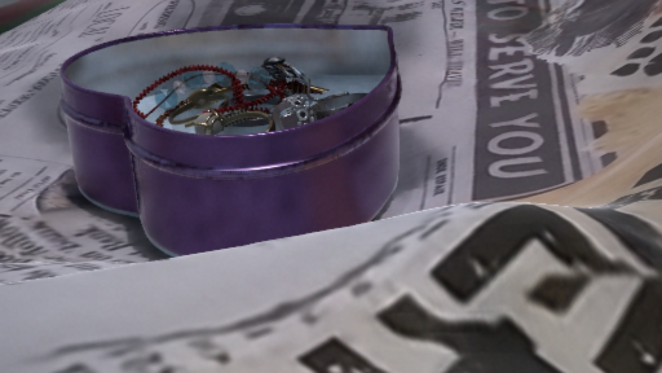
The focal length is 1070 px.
**Length of the straight line joining point (349, 9) and the gold ring near (204, 123)?**
174 mm.

**Distance of point (298, 58) relative to point (519, 11)?**
125 mm.

**Please identify which of point (573, 268) and the gold ring near (204, 123) is nearest the camera.**
Point (573, 268).

**I want to know how far point (101, 188) is from point (573, 268).**
162 mm.

**Work out whether point (349, 9) or point (543, 100) is the more distant one.**
Point (349, 9).

**If I'm looking through this camera, how far away is point (298, 58)?**
354 mm.

